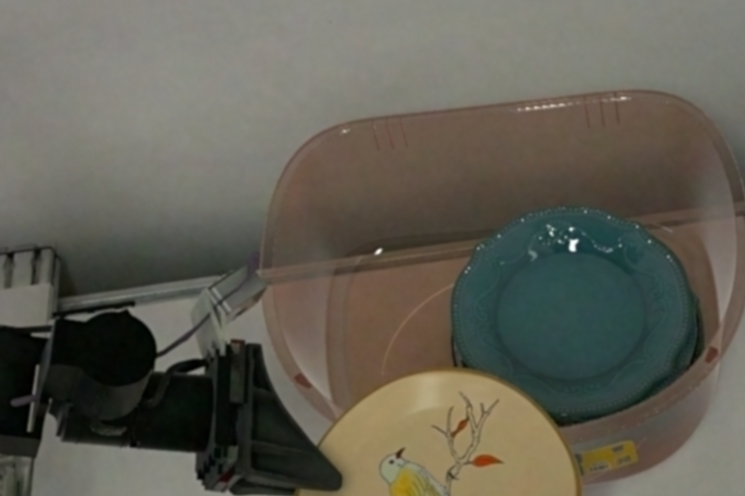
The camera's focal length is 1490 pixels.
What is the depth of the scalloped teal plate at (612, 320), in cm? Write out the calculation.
Physical span: about 21.3 cm
Edge pixels: (474, 247), (673, 366)
Span in pixels = sqrt((673 - 474)^2 + (366 - 247)^2) = 232 px
Distance from the camera = focal length * physical span / span in pixels = 1490 * 21.3 / 232 = 136.8 cm
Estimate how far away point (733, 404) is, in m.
1.319
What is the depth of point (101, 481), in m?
1.403
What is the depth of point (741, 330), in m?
1.358
